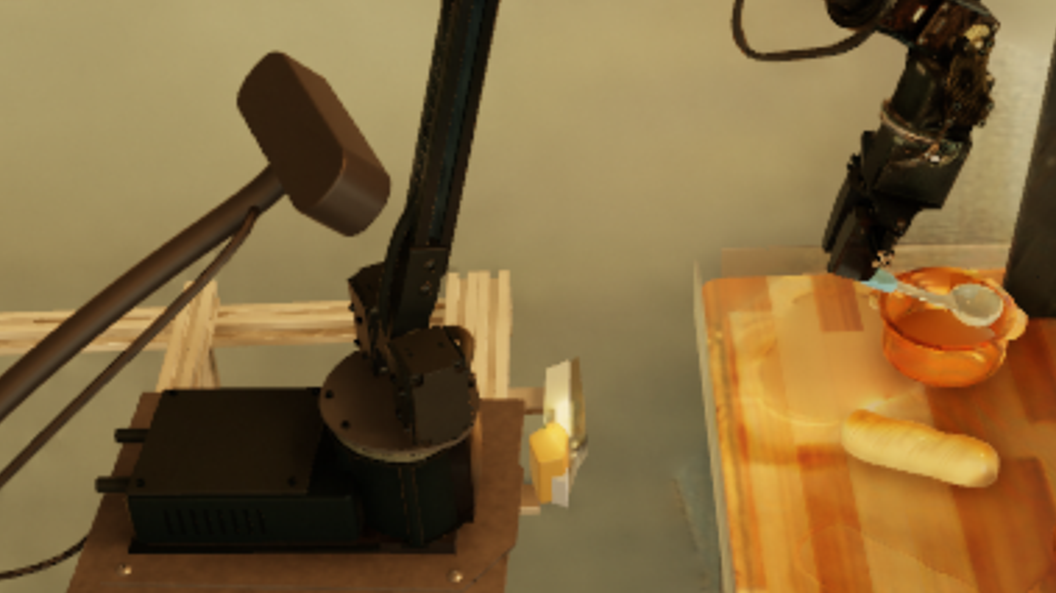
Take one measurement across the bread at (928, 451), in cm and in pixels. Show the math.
Physical size ≈ 9.8 cm
Endpoints: (838, 429), (997, 468)
Size in pixels = √((997 − 838)² + (468 − 429)²) = 164 px
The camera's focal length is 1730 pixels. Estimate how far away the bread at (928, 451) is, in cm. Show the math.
Depth = focal length × physical size / size in pixels = 1730 × 9.8 / 164 = 103.4 cm
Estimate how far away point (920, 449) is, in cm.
104.2
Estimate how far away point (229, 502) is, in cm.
89.4
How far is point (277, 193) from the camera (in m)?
0.622
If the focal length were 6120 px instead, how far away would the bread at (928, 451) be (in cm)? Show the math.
Depth = focal length × physical size / size in pixels = 6120 × 9.8 / 164 = 365.7 cm
